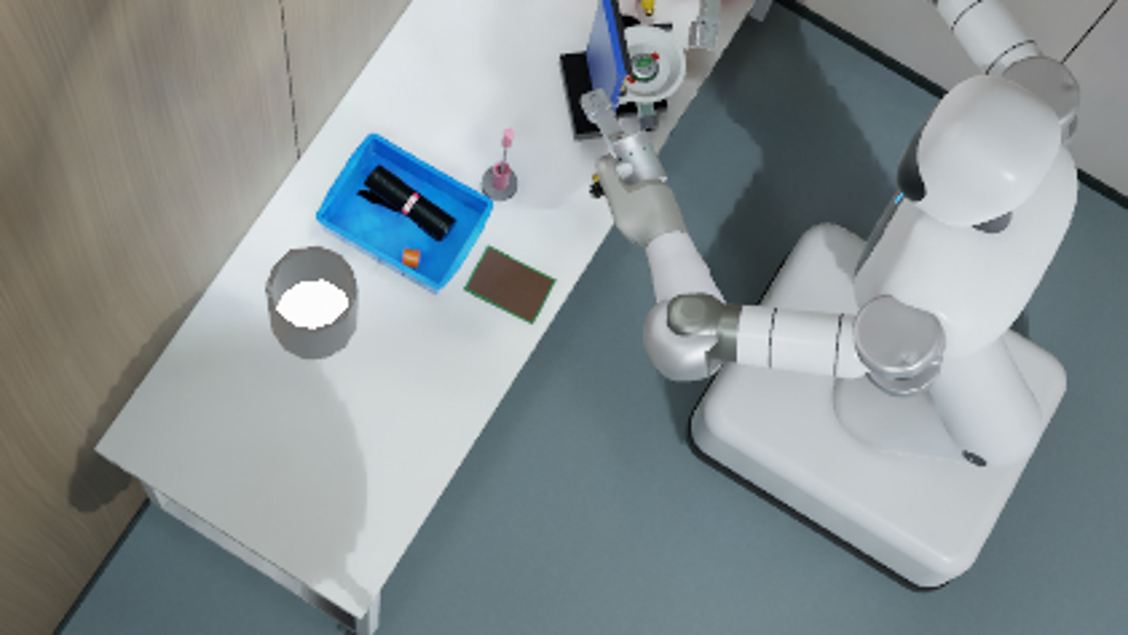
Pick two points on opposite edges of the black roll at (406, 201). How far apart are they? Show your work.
True size ≈ 16.5 cm
Endpoints: (367, 178), (452, 229)
Size in pixels = sqrt((452 - 367)^2 + (229 - 178)^2) = 99 px
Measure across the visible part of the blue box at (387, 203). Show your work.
True size ≈ 25.1 cm
Endpoints: (337, 175), (470, 251)
Size in pixels = sqrt((470 - 337)^2 + (251 - 175)^2) = 153 px
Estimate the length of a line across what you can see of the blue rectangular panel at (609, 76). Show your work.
True size ≈ 18.3 cm
Endpoints: (574, 53), (664, 112)
Size in pixels = sqrt((664 - 574)^2 + (112 - 53)^2) = 108 px
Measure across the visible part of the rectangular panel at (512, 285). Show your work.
True size ≈ 13.2 cm
Endpoints: (474, 266), (546, 302)
Size in pixels = sqrt((546 - 474)^2 + (302 - 266)^2) = 80 px
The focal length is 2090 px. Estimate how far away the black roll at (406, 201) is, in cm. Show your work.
Depth = focal length * true size / size in pixels = 2090 * 16.5 / 99 = 348.3 cm
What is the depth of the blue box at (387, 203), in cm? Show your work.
Depth = focal length * true size / size in pixels = 2090 * 25.1 / 153 = 342.9 cm
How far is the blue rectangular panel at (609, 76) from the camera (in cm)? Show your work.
Depth = focal length * true size / size in pixels = 2090 * 18.3 / 108 = 354.1 cm
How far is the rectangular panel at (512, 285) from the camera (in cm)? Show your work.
Depth = focal length * true size / size in pixels = 2090 * 13.2 / 80 = 344.9 cm
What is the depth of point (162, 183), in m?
2.840
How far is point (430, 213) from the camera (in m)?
3.439
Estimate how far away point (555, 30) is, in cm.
362.4
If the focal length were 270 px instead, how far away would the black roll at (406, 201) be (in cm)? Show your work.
Depth = focal length * true size / size in pixels = 270 * 16.5 / 99 = 45.0 cm
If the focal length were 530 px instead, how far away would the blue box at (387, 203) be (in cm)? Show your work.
Depth = focal length * true size / size in pixels = 530 * 25.1 / 153 = 86.9 cm
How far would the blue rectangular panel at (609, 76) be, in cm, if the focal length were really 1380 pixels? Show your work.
Depth = focal length * true size / size in pixels = 1380 * 18.3 / 108 = 233.8 cm
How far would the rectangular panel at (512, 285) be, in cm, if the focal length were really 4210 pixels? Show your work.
Depth = focal length * true size / size in pixels = 4210 * 13.2 / 80 = 694.6 cm
